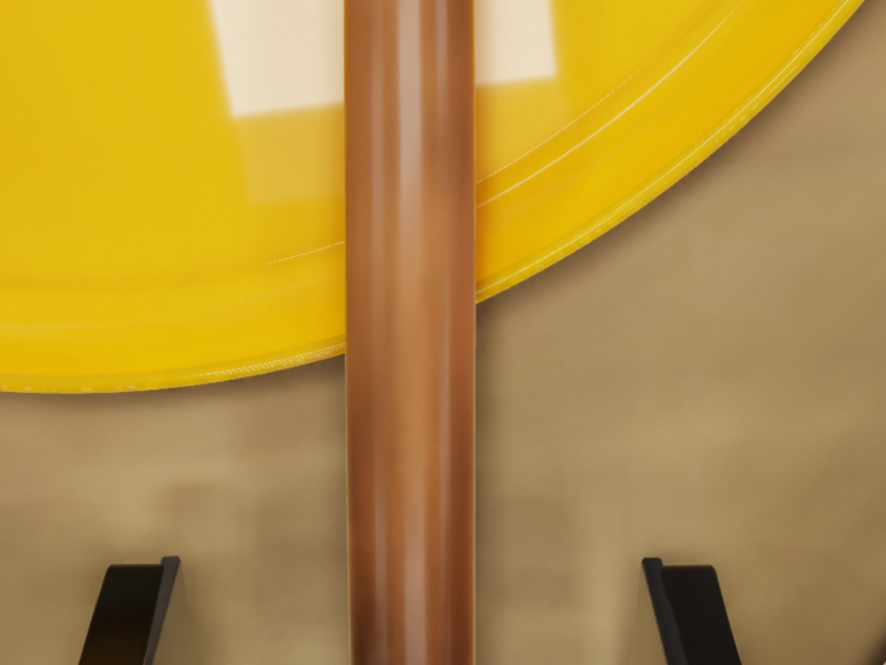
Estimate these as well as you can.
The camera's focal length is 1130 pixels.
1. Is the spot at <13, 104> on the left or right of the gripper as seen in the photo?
left
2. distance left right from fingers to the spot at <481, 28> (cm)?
right by 0.6 cm
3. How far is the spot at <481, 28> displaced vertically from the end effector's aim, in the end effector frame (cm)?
up by 5.7 cm
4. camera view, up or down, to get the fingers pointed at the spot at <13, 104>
up
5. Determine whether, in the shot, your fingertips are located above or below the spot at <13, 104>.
below
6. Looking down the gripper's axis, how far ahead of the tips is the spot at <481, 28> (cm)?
1.7 cm
